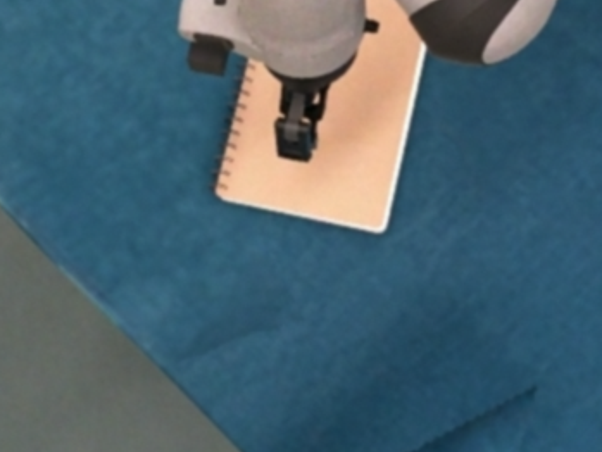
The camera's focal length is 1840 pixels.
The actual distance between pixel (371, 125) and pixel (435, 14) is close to 1.2 feet.
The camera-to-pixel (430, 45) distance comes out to 3.9 feet.
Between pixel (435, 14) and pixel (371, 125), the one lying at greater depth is pixel (371, 125).
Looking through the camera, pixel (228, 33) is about 4.2 feet away.
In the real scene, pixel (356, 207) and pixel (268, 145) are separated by 0.3 feet, point to point.
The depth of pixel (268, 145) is 5.0 feet.
